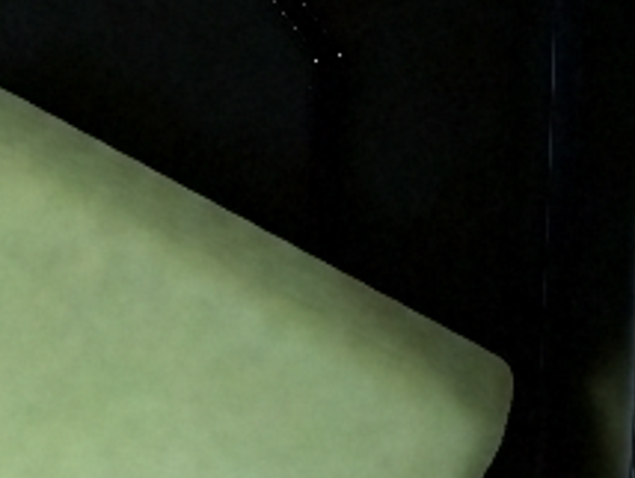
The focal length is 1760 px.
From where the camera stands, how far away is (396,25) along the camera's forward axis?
0.609ft

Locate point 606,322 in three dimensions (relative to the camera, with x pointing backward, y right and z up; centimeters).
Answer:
(-16.4, 2.7, -0.8)

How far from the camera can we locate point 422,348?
0.578 ft

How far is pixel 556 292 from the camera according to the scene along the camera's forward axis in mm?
185

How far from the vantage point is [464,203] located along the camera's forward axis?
188 mm

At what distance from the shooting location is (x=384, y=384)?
16.8 centimetres

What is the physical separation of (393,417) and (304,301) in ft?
0.05

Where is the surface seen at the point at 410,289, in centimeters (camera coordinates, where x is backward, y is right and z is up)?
(-19.1, 1.0, -0.6)

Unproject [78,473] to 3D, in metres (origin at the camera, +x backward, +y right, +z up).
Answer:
(-0.175, -0.024, -0.024)

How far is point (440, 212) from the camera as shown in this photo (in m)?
0.19

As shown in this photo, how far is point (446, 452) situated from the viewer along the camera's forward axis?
168 millimetres

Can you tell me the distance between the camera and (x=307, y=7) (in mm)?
187

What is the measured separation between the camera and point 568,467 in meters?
0.18
